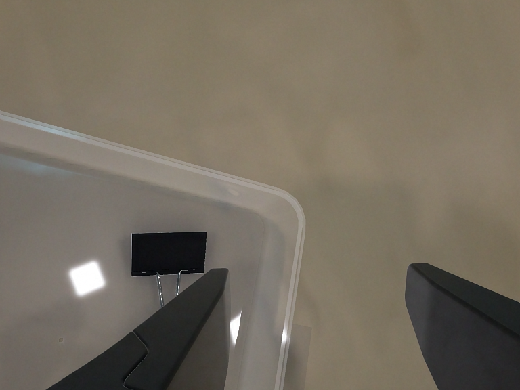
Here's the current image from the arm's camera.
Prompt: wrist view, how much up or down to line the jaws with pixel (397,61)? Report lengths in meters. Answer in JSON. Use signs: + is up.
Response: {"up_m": 0.043}

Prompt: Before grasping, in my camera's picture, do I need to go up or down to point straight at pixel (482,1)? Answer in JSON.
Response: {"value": "up"}

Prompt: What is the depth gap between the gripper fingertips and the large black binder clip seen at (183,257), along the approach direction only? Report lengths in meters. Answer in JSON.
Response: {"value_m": 0.088}

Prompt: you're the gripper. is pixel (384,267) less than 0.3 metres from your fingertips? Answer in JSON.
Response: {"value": true}

